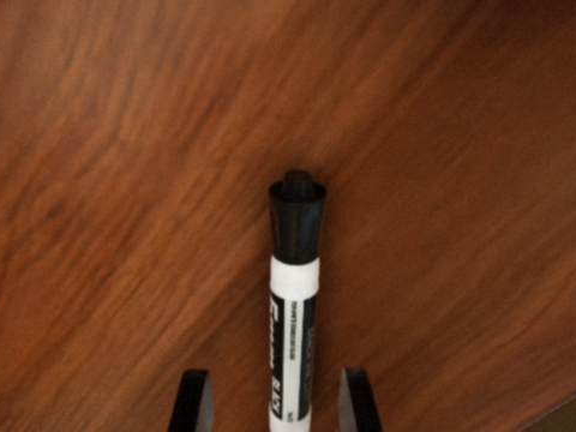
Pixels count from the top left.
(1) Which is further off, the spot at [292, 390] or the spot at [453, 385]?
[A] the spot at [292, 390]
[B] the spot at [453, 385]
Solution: B
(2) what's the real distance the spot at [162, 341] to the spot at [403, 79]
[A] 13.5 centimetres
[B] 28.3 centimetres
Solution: A
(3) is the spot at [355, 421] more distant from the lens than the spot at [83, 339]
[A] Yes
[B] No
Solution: B
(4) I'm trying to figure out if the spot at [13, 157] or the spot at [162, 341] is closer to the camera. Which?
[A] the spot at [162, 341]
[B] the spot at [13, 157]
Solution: B
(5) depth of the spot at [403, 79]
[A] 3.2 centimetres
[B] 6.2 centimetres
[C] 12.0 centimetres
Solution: C
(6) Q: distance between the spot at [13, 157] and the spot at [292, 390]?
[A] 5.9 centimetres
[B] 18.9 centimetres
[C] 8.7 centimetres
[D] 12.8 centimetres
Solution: D
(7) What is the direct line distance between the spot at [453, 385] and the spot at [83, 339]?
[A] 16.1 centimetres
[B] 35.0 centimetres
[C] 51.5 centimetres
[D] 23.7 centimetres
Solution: A
